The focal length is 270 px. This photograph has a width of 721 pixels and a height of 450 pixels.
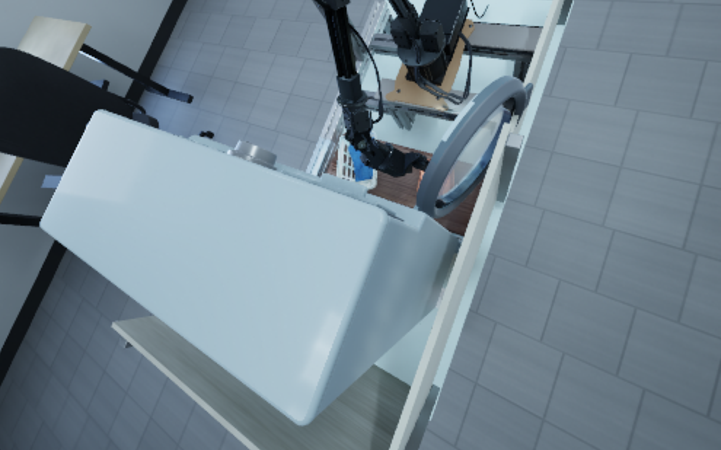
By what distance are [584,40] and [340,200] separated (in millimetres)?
1889

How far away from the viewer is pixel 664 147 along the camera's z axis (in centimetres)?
103.2

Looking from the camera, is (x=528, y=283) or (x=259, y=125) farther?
(x=259, y=125)

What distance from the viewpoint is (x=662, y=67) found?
1056mm

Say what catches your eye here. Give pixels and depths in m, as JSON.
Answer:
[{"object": "washing machine door", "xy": [479, 137], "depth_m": 0.389}, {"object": "white basket", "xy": [367, 182], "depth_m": 0.720}]

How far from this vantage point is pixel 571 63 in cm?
123.8

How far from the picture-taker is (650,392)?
1.006 m

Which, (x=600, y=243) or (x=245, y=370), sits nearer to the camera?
(x=245, y=370)

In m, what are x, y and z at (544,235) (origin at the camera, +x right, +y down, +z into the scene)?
(0.925, 0.047, 1.230)

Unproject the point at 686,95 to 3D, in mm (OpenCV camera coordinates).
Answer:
(1548, -612, 1006)

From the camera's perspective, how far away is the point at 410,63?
1.677 ft

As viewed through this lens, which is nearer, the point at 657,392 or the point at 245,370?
the point at 245,370

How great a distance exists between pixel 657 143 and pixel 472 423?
158.7cm

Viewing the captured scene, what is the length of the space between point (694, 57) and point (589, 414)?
172.8 cm

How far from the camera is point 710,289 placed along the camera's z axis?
3.070ft

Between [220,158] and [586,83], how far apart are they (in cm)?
175.9

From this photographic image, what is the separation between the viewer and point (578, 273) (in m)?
1.151

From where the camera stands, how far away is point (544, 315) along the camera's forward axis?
1.202 meters
